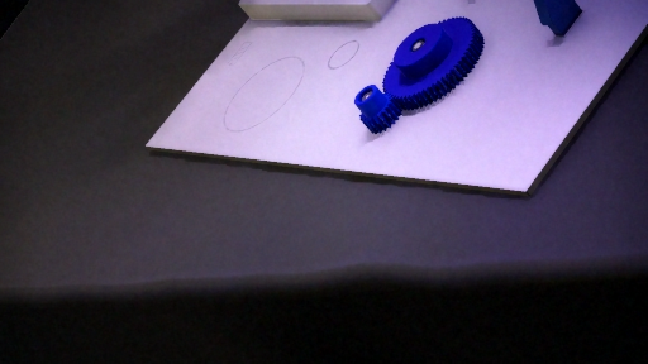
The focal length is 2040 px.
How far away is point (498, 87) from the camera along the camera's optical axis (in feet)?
3.534

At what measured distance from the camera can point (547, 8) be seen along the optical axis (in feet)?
3.482

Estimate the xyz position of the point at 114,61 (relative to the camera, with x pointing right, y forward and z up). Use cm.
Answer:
(-15.0, 145.7, 8.6)

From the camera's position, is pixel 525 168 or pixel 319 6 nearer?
pixel 525 168

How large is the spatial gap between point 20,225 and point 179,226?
0.188 m

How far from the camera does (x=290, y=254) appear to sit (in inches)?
43.42

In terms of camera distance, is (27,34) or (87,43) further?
(27,34)

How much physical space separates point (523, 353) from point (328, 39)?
1.013 feet

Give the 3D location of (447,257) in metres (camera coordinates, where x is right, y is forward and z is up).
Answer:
(0.061, 1.006, -0.037)

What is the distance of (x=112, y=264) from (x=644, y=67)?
0.380 metres

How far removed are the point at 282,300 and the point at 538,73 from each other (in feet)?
0.606

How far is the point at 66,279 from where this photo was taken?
4.133ft

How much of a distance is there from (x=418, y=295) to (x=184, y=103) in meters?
0.344

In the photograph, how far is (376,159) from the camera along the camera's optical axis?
1.106 metres

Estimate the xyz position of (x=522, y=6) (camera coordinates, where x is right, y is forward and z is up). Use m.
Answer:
(0.109, 1.122, 0.097)

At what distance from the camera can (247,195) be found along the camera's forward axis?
46.62 inches

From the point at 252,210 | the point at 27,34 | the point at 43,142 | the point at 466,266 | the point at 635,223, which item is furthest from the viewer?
the point at 27,34

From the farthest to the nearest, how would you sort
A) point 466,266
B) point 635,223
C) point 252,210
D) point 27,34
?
point 27,34 → point 252,210 → point 466,266 → point 635,223

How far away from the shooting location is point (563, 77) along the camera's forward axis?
1042 mm

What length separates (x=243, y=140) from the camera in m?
1.224

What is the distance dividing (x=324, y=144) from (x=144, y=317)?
0.158 m

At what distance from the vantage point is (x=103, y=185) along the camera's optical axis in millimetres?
1322

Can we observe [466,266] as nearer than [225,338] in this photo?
Yes
